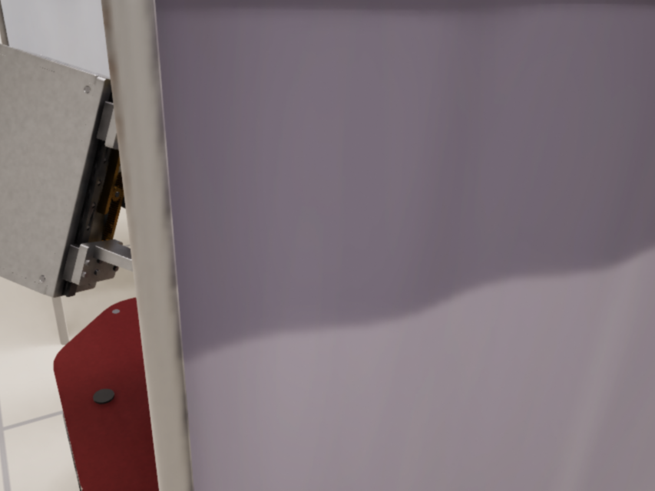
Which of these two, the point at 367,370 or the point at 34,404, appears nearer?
the point at 367,370

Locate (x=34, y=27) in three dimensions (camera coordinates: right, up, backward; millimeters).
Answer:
(-524, 391, -1175)

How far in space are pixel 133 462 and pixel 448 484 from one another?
0.441m

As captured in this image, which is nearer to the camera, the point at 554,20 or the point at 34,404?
the point at 554,20

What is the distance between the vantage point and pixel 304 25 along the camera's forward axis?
1.004 ft

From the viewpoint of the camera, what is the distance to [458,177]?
0.384 meters

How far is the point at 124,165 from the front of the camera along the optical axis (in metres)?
0.275

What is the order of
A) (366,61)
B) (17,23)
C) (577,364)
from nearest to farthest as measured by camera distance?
(366,61), (577,364), (17,23)

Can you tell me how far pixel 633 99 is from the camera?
40.8 centimetres

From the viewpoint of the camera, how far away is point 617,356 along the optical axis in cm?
56.6

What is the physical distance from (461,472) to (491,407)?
0.238 ft

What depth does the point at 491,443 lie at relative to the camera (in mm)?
547

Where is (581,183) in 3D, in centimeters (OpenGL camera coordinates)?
(17.2, 4.2, -43.2)

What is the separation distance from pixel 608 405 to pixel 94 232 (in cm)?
48.0

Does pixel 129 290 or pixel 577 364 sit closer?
pixel 577 364

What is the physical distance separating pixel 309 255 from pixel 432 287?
93 mm

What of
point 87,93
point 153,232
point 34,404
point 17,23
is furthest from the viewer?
point 34,404

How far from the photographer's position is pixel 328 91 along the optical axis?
324 mm

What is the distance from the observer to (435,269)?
0.410m

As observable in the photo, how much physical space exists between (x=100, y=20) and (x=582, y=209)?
1.038 m

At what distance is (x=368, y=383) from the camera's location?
1.410ft

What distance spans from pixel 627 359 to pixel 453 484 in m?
0.195

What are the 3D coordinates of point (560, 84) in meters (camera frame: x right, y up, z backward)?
(0.143, 0.099, -0.391)
